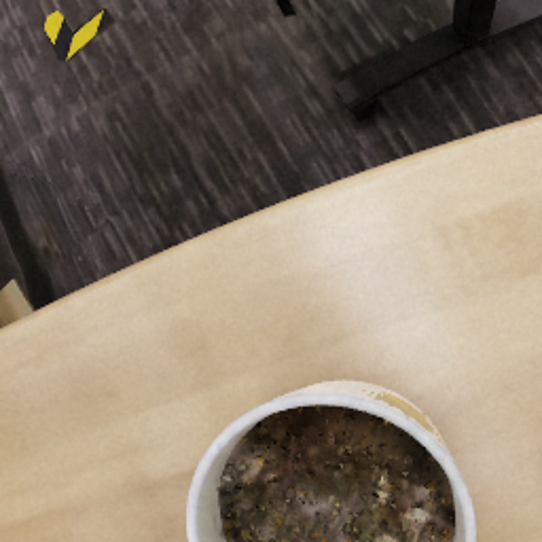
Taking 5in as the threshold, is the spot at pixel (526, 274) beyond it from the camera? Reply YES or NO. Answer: YES
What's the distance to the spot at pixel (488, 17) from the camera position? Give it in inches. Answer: Roughly 37.7in.
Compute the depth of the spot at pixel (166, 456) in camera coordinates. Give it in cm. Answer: It's roughly 22.0cm from the lens.
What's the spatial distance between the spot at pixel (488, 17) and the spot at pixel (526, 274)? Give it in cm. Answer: They're about 93.4cm apart.
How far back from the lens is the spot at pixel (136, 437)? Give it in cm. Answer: I'd say 22.3cm.
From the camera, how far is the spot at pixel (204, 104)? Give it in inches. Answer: The camera is 49.1in from the spot at pixel (204, 104).
